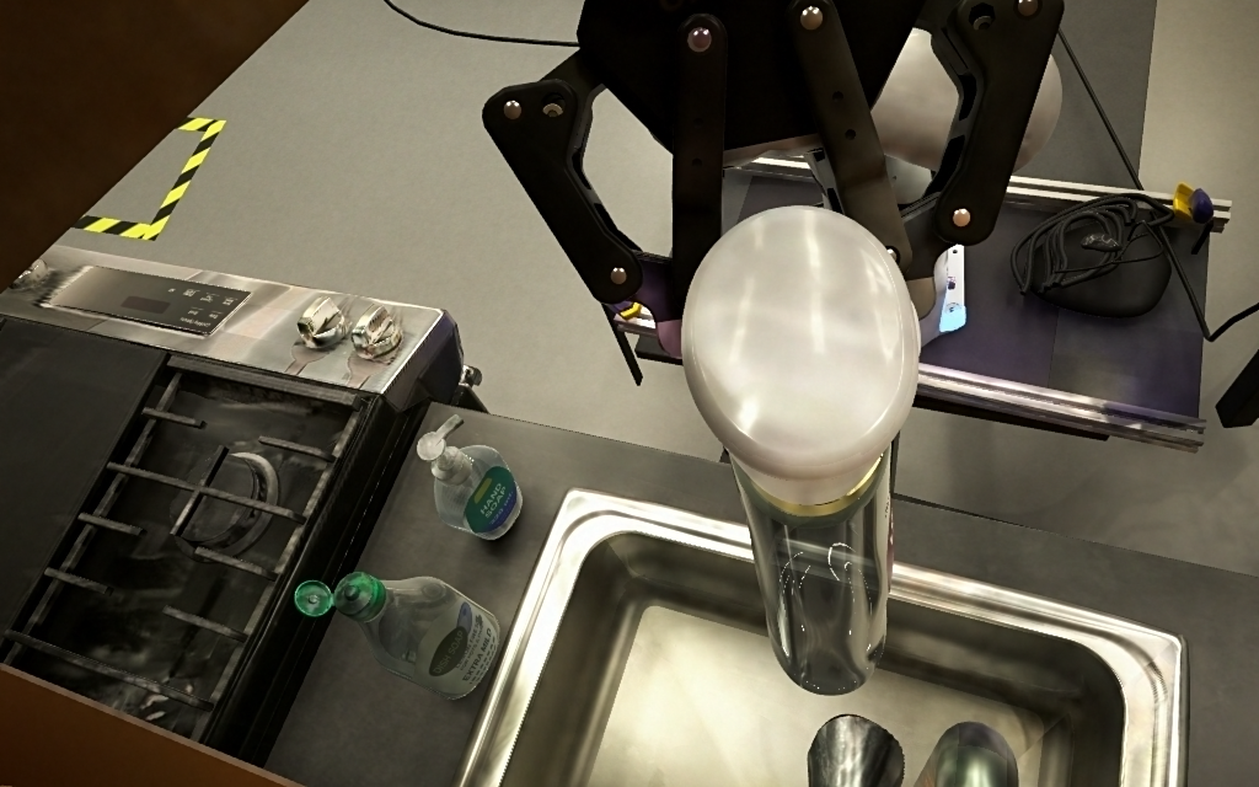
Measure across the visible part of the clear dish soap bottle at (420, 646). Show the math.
Actual size ≈ 7.9 cm
Endpoints: (402, 678), (455, 589)
Size in pixels = √((455 − 402)² + (678 − 589)²) = 104 px
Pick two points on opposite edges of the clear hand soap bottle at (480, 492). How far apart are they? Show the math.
Actual size ≈ 7.6 cm
Endpoints: (452, 527), (505, 463)
Size in pixels = √((505 − 452)² + (527 − 463)²) = 83 px
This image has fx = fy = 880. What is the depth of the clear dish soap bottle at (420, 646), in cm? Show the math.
Depth = focal length × actual size / size in pixels = 880 × 7.9 / 104 = 66.8 cm
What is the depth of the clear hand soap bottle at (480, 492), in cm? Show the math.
Depth = focal length × actual size / size in pixels = 880 × 7.6 / 83 = 80.6 cm
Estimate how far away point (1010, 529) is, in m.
0.765
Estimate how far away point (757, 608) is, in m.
0.894
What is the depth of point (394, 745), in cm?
79.4
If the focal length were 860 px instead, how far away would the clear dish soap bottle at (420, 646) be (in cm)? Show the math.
Depth = focal length × actual size / size in pixels = 860 × 7.9 / 104 = 65.3 cm
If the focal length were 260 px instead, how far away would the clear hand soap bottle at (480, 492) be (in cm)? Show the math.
Depth = focal length × actual size / size in pixels = 260 × 7.6 / 83 = 23.8 cm
